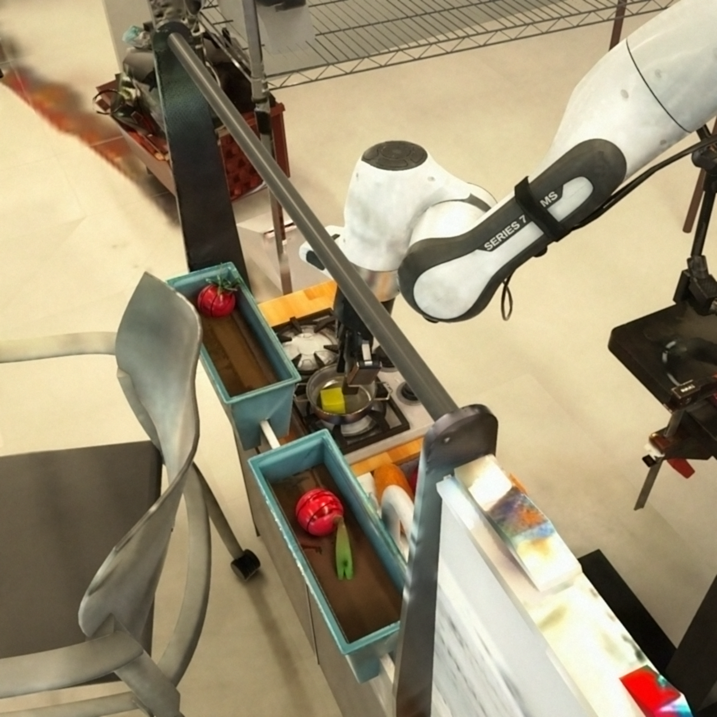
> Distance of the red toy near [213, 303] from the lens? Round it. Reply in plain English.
Around 1.16 metres.
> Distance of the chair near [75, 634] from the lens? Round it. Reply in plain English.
Around 1.12 metres.
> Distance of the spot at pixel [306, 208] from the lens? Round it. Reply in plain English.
Around 0.73 metres.
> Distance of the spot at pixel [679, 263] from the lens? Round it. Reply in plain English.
Around 2.31 metres.
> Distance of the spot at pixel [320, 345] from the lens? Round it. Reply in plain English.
Around 1.29 metres.
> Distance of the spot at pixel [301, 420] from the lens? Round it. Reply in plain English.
Around 1.18 metres.
